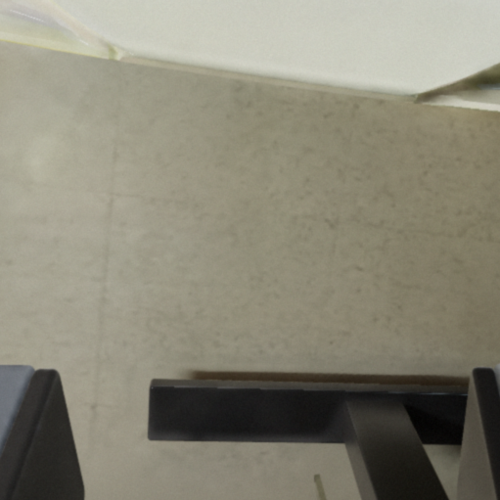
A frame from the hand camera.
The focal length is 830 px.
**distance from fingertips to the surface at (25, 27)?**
That's about 9.9 in.

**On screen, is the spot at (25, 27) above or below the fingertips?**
The spot at (25, 27) appears above the fingertips in the picture.

